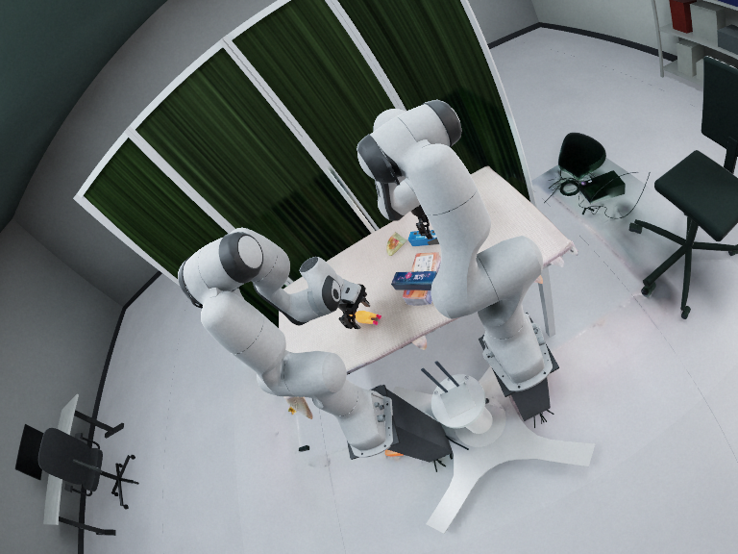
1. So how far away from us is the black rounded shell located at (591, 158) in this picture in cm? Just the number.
188.2
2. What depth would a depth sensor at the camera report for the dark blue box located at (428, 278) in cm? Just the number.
110.2
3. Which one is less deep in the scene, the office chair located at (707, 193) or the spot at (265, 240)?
spot at (265, 240)
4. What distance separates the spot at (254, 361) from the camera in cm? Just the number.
65.6
